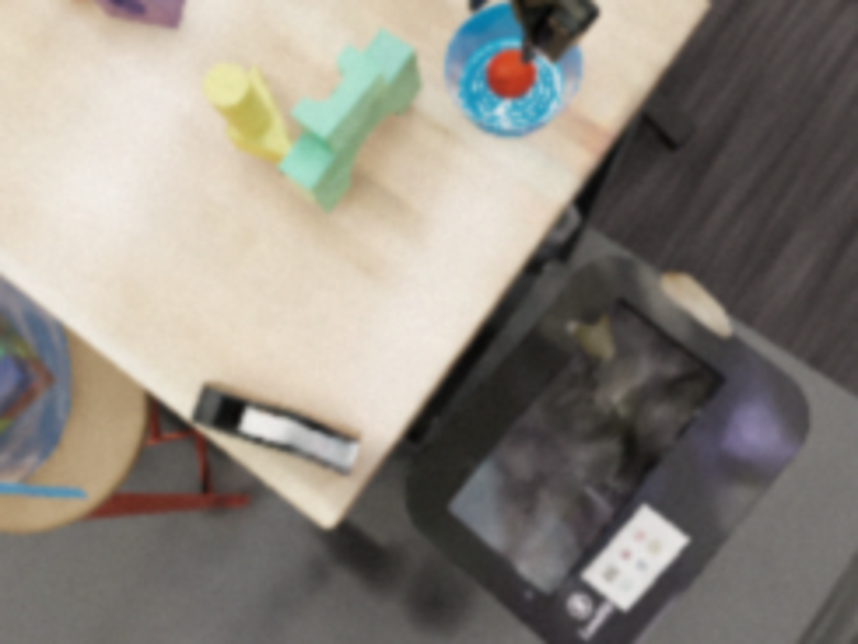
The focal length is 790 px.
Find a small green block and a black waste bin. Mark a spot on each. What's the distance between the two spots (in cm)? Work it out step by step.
Small green block: at (355, 106), depth ≈ 64.0 cm
Black waste bin: at (562, 428), depth ≈ 115.3 cm
Offset in the image plane ≈ 42.8 cm
Depth offset = 115.3 − 64.0 = 51.3 cm
Total distance = √(offset in the image plane² + depth offset²) = √(42.8² + 51.3²) = 66.8 cm
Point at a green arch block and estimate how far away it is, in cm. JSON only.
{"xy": [323, 180], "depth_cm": 68.0}
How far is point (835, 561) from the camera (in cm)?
155.8
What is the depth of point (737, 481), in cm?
108.1
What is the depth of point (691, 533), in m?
1.078
